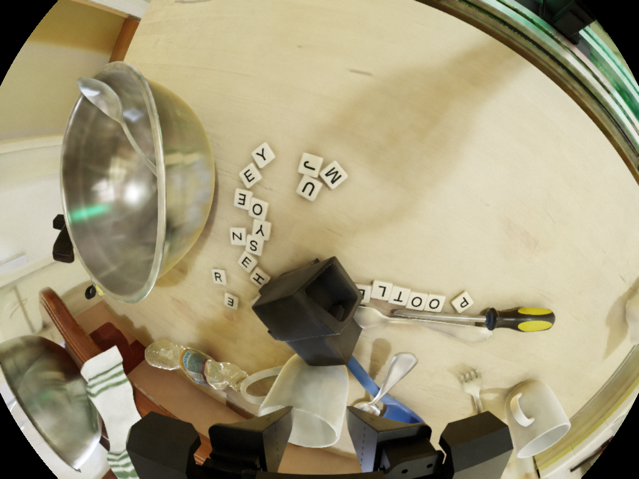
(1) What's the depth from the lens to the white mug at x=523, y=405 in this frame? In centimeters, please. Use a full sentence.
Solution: Seen from the camera, the white mug at x=523, y=405 lies at a depth of 18.5 centimeters.
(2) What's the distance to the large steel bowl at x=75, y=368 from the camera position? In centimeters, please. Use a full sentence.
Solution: Measured from the camera, the large steel bowl at x=75, y=368 is 20.9 centimeters away.
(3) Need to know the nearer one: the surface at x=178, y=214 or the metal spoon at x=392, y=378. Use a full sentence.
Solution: Comparing the surface at x=178, y=214 with the metal spoon at x=392, y=378, the nearer to the camera is the surface at x=178, y=214.
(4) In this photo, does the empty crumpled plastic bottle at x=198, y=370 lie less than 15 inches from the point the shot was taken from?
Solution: Yes
